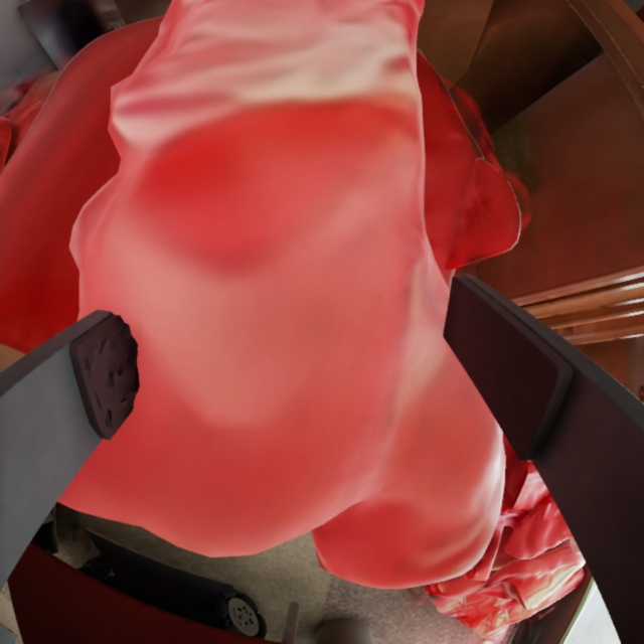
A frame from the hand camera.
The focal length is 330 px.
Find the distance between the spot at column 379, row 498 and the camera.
Roughly 9.6 cm

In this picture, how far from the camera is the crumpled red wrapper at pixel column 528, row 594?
Roughly 36.7 cm

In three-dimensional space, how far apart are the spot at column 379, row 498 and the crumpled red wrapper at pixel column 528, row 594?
Roughly 60.7 cm

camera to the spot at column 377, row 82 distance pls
Roughly 6.7 cm

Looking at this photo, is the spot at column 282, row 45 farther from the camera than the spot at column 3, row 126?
No

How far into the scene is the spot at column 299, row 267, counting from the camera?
Roughly 6.2 cm

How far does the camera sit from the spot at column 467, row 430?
Roughly 9.6 cm

